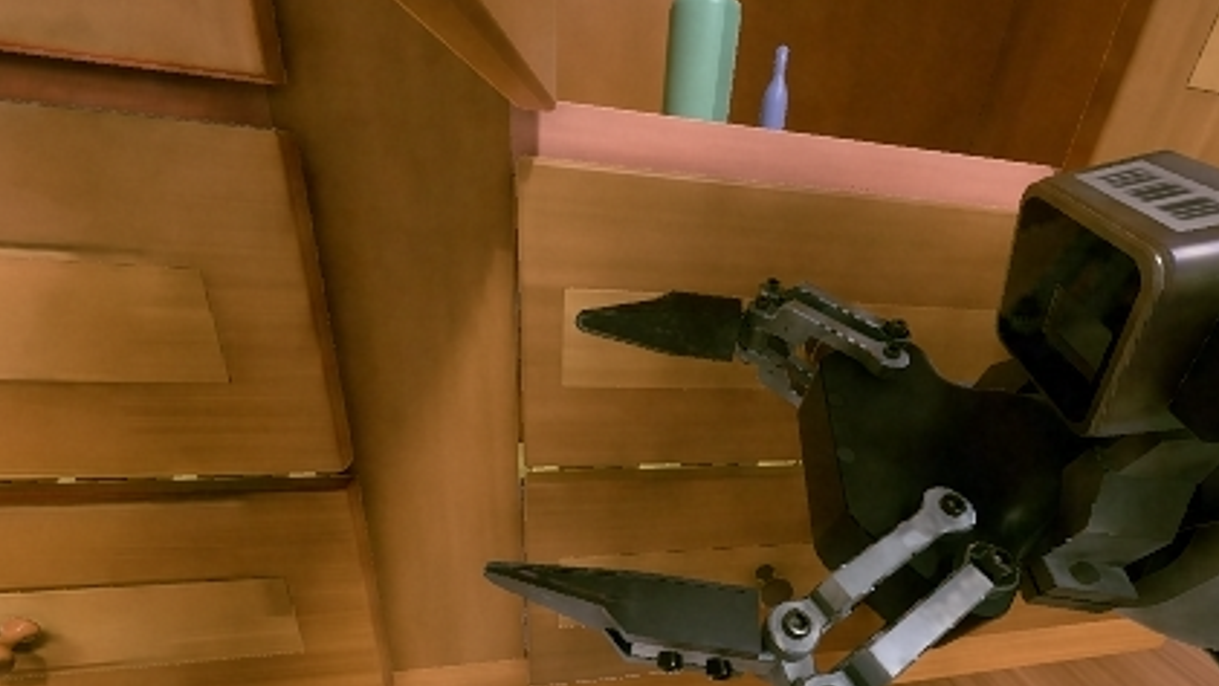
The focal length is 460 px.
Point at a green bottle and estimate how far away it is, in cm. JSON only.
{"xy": [710, 15], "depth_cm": 38.2}
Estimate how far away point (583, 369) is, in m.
0.291
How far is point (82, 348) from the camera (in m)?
0.237
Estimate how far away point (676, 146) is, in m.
0.272
